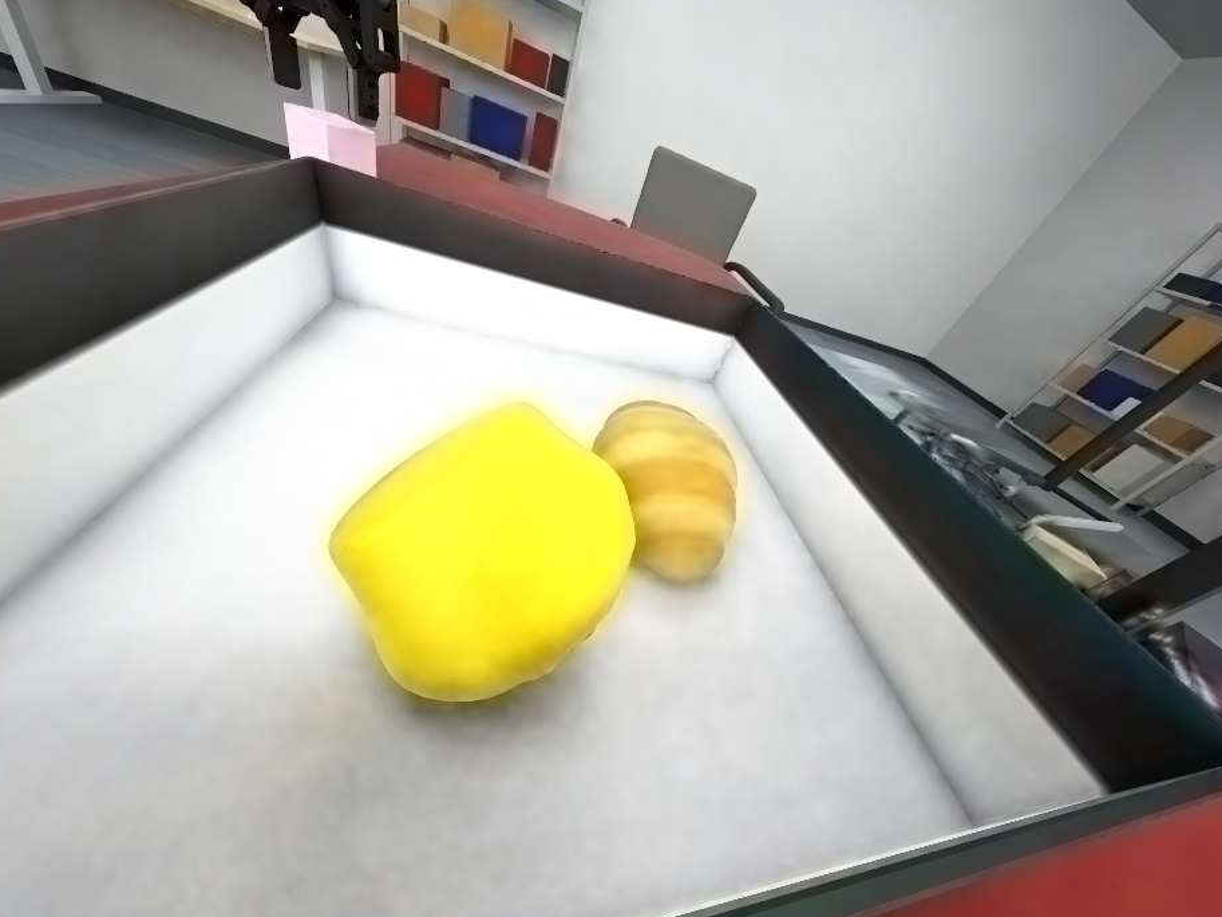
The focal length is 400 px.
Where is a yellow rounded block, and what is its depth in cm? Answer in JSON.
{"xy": [458, 554], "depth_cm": 7.1}
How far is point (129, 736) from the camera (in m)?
0.08
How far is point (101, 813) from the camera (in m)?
0.07
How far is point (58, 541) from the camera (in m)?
0.10
